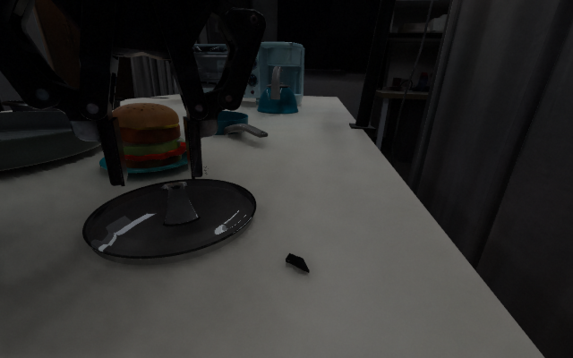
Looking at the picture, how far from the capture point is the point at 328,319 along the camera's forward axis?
109 millimetres

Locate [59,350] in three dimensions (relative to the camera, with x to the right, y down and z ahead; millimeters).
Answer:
(-84, 63, 94)

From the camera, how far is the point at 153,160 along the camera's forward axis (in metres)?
0.262

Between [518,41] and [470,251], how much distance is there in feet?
2.479

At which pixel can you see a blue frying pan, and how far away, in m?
(230, 125), 0.433 m

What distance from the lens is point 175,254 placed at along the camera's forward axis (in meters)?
0.135

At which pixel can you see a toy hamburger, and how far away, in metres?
(143, 117), 0.246 metres

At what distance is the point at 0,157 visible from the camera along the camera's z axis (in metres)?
0.235

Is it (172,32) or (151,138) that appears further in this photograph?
(151,138)

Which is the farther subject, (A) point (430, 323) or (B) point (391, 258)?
(B) point (391, 258)

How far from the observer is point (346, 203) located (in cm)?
21.1

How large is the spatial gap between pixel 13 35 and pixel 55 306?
4.75 inches

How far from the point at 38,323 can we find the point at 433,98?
1681 mm

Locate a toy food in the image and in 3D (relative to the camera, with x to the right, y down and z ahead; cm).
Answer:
[149, 136], at (-13.7, -4.2, 25.2)

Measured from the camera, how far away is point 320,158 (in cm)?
33.0

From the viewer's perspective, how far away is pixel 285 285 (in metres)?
0.126

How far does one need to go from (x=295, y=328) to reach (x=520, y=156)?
0.986 metres

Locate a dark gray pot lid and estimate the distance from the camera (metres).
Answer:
[215,209], 0.171 metres

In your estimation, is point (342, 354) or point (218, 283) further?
point (218, 283)

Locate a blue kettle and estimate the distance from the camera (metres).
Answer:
[279,102], 0.725 metres

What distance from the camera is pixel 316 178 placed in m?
0.263

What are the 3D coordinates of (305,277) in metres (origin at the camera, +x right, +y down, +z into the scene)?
(0.010, 0.051, 0.132)
